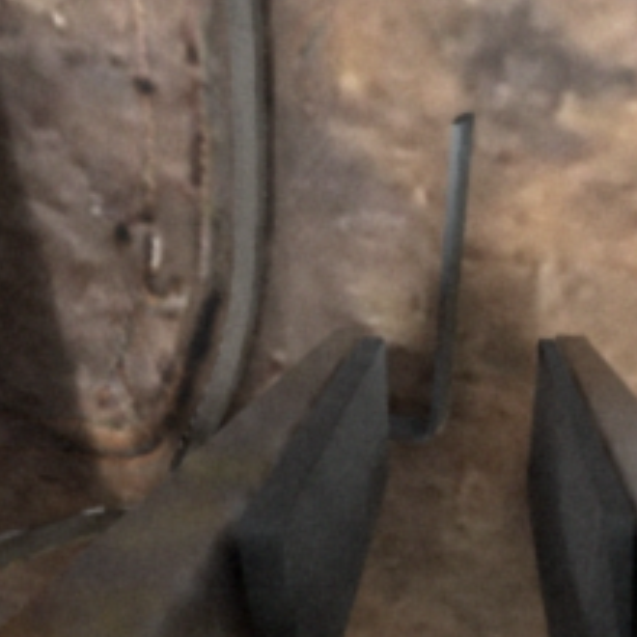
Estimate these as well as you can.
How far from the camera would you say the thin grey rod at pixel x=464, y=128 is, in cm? Roughly 9.6 cm.
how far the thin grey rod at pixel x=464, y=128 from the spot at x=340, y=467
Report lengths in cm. Roughly 7.3 cm in a straight line.
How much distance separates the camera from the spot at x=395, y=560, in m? That's 0.133 m.
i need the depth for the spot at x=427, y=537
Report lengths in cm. 12.7 cm from the camera.
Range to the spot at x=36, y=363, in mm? Its depth is about 157 mm.
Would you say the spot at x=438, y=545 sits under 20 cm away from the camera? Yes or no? yes
